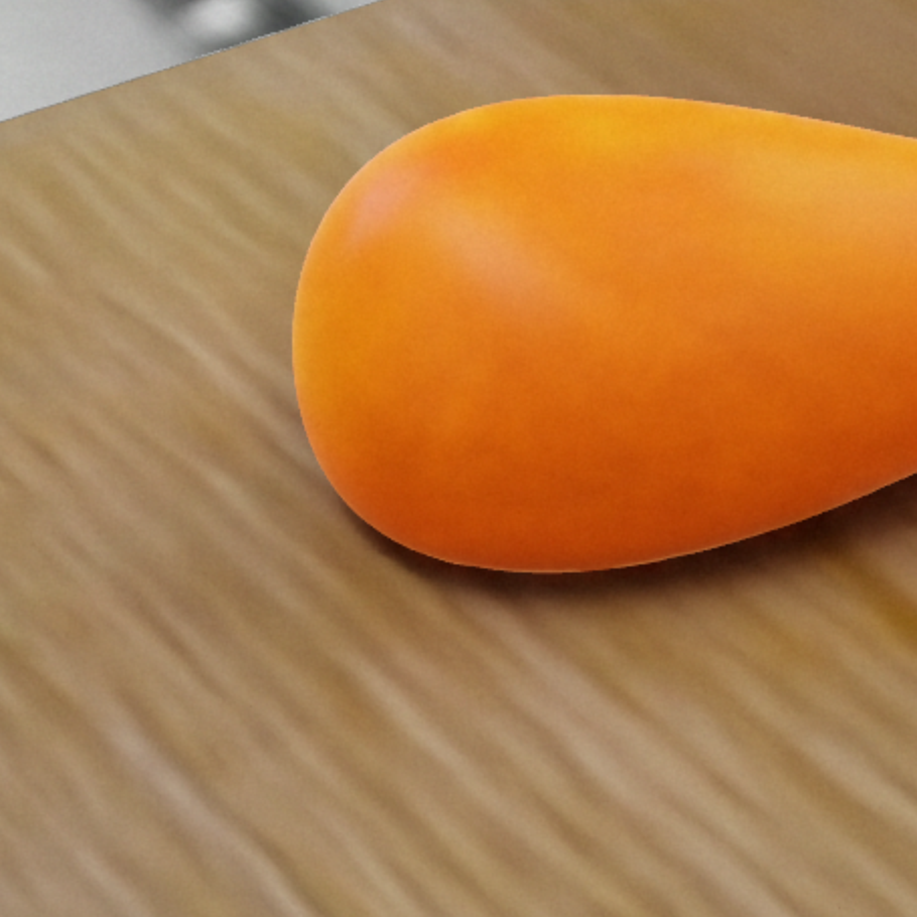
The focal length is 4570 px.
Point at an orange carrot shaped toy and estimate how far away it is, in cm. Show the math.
Location: (605, 375)
Opposite edges: (795, 115), (795, 521)
Apparent size = 521 - 115 = 406 px
Actual size ≈ 3.1 cm
Depth = focal length · actual size / apparent size = 4570 · 3.1 / 406 = 34.9 cm
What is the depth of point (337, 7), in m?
1.987
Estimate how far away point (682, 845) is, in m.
0.308
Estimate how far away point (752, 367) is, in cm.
32.9
